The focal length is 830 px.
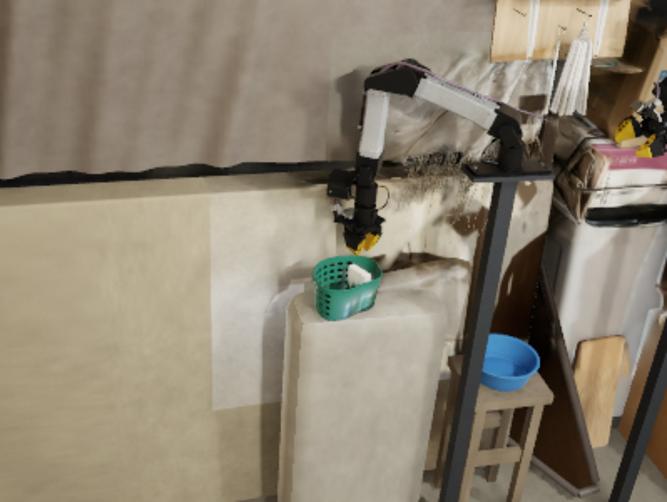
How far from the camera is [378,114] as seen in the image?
6.542 ft

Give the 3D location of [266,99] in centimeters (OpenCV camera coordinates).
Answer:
(-16.8, -38.1, 207.3)

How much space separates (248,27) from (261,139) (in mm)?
298

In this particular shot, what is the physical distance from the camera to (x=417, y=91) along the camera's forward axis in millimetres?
1932

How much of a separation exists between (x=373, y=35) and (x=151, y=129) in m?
0.597

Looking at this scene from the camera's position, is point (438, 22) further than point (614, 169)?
No

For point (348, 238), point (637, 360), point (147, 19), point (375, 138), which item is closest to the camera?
point (147, 19)

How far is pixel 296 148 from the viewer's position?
2.143 meters

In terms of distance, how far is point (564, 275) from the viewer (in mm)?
2776

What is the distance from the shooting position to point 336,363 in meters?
2.271

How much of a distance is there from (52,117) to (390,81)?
80.2 cm

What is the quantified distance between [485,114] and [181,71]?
0.734 meters

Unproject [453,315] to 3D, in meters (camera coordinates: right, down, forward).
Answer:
(0.346, 0.185, 2.384)

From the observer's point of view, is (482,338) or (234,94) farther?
(482,338)

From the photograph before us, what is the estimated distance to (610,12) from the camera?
2.223 meters

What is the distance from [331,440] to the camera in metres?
2.410

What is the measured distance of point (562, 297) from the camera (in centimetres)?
280.7

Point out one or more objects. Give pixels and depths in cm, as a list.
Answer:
- tall cream block (366, 400): 236.5 cm
- wooden hanging rack (514, 32): 217.1 cm
- green plastic basket (343, 297): 213.8 cm
